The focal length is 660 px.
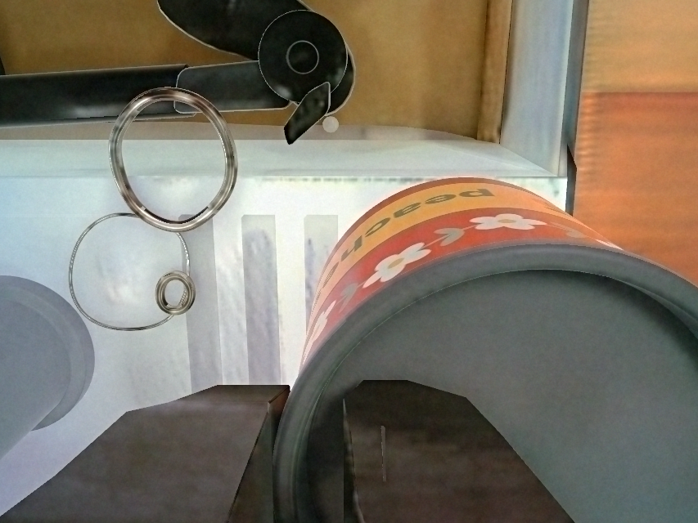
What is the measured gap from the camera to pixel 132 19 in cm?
26.6

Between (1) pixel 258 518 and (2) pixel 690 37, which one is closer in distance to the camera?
(1) pixel 258 518

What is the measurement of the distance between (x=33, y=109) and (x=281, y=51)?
9.4 centimetres

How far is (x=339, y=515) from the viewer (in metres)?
0.09

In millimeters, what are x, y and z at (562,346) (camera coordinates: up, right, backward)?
(-10, 26, -80)

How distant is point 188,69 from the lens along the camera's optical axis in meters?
0.23

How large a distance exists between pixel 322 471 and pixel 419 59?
8.53 inches

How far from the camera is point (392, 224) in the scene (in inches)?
4.11

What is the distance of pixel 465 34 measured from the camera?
0.27 meters

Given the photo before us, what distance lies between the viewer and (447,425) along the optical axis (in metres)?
0.07

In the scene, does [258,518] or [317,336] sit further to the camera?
[317,336]

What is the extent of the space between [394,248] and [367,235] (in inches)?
0.73

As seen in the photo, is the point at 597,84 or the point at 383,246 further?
the point at 597,84

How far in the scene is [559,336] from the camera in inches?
3.15

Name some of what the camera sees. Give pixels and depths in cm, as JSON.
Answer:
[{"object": "metal rings", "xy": [156, 223], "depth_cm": 18.8}]

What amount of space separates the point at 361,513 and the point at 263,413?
1.8 cm

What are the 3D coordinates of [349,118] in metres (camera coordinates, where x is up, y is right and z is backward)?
(0.060, 0.000, -0.276)

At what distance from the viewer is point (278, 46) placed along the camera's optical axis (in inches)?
8.54
